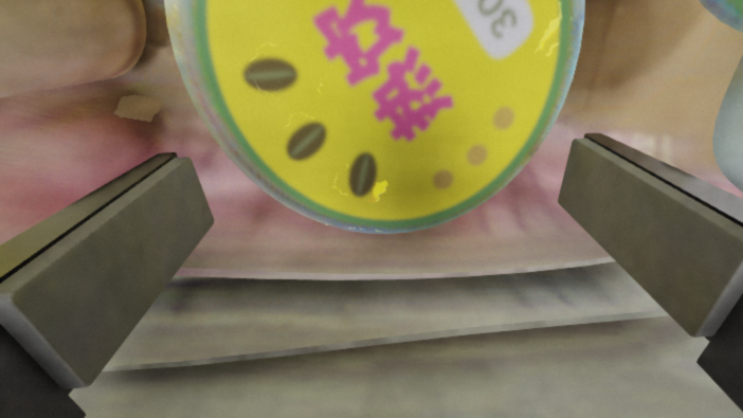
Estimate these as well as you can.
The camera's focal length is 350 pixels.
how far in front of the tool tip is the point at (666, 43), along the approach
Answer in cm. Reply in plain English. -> 11.1 centimetres more.
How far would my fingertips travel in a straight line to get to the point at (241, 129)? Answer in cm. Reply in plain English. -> Approximately 3.9 centimetres.
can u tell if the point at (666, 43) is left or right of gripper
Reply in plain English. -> Right, as far as I can tell.
